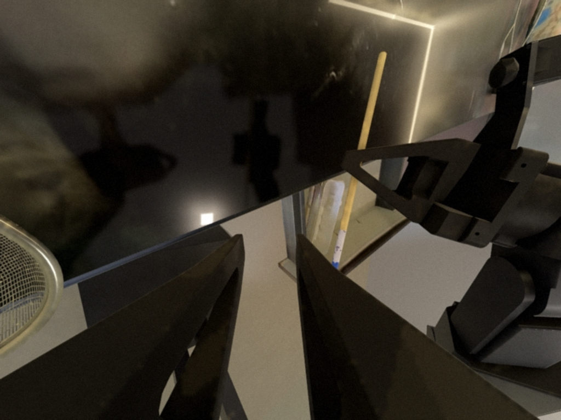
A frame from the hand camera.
[request] How far away is the surface at (498, 342) from the hand's fingertips? Give it in cm.
[reply] About 27.6 cm straight-line.
[request] What's the sideways correction so the jaws line up with the surface at (481, 284)? Give it in cm.
[reply] Close to 21.6 cm to the right.
[request] Are the gripper fingertips closer than 8 cm to the surface at (550, 256)? Answer yes or no.
[reply] no
[request] How far is the surface at (481, 284) in front of your fingers, counting only the direction they point? Give it in cm.
[reply] I'd say 6.2 cm.
